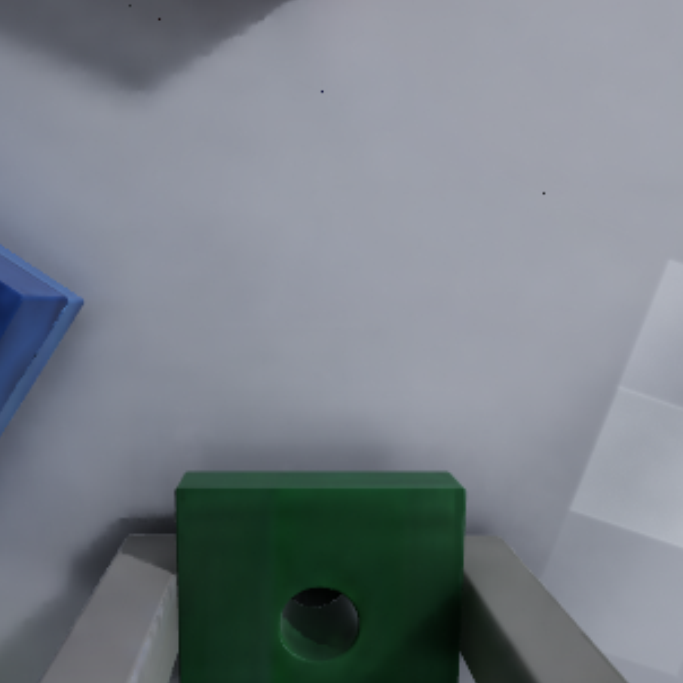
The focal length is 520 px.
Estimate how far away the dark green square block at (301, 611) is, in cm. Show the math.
Physical size ≈ 5.9 cm
Endpoints: (179, 611), (460, 611)
Size in pixels = 460 - 179 = 281 px
Distance from the camera = focal length * physical size / size in pixels = 520 * 5.9 / 281 = 10.9 cm
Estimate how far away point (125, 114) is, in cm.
12.1
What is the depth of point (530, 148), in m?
0.122
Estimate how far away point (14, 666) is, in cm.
13.3
